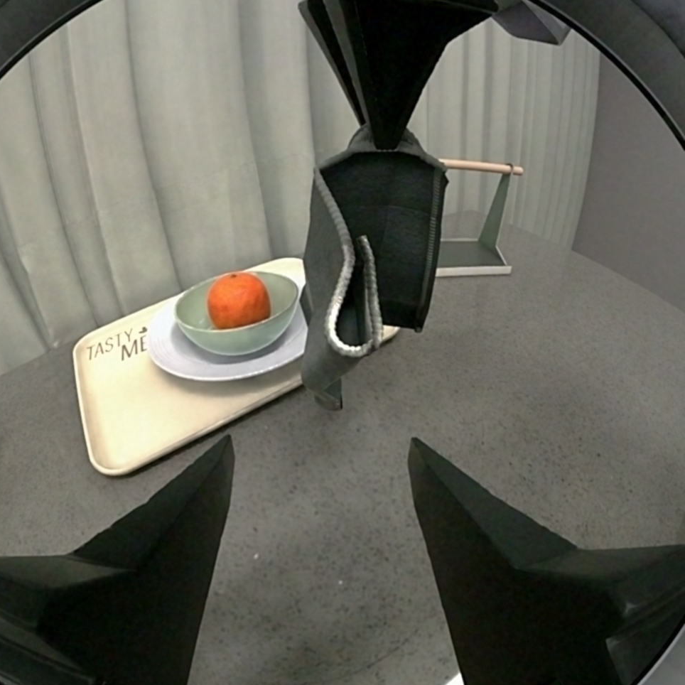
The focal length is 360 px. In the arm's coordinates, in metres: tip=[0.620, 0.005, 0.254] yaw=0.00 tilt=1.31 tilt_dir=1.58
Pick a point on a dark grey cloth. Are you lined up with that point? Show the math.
Dark grey cloth: at (345, 301)
Spot straight below the gripper: (331, 589)
Gap right in the picture ~ 0.012 m
Gap up in the picture ~ 0.080 m
Picture right, in the arm's axes = (cos(yaw), sin(yaw)) = (cos(0.00), sin(0.00)) = (1.000, 0.000)
Picture up, in the arm's axes = (-sin(yaw), cos(yaw)) = (0.000, 1.000)
Move = gap right * picture right + gap up * picture up = 0.012 * (1.000, 0.000) + 0.080 * (0.000, 1.000) = (0.012, 0.080) m
Goal = tip + move = (0.620, 0.005) + (0.012, 0.080) = (0.632, 0.085) m
Distance to move = sqrt(0.012**2 + 0.080**2) = 0.081 m
Lined up (within 0.02 m)? 0.081 >= 0.02, so no
